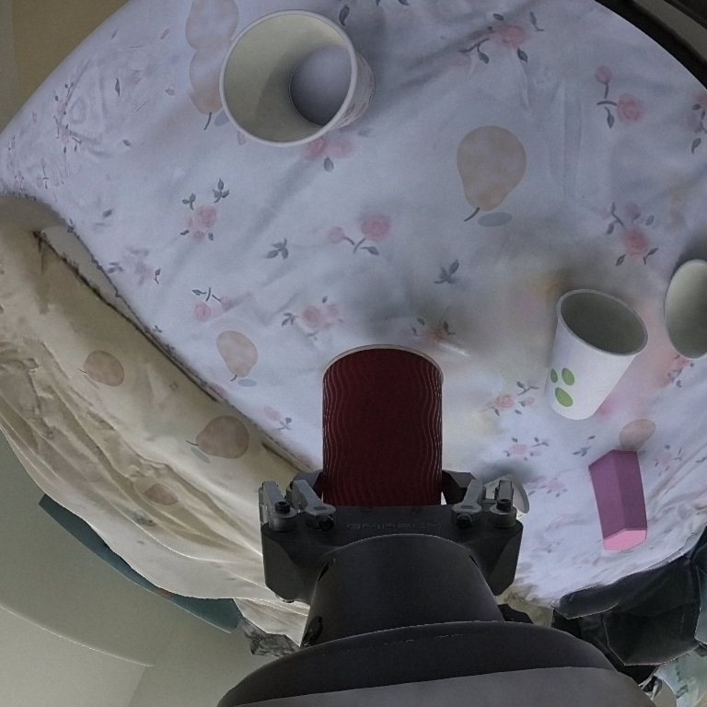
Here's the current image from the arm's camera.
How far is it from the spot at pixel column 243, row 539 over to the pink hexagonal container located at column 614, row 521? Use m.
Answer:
Estimated: 0.538 metres.
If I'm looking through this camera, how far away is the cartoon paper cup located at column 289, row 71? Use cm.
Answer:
Somewhere near 15.9 centimetres.
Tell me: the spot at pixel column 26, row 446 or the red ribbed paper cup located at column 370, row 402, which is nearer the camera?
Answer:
The red ribbed paper cup located at column 370, row 402, it seems.
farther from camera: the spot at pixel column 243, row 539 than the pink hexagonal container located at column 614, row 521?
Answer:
yes
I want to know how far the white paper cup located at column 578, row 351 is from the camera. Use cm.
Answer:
That's 19.0 centimetres.
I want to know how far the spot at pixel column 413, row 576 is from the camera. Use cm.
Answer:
The camera is 6.0 centimetres from the spot at pixel column 413, row 576.
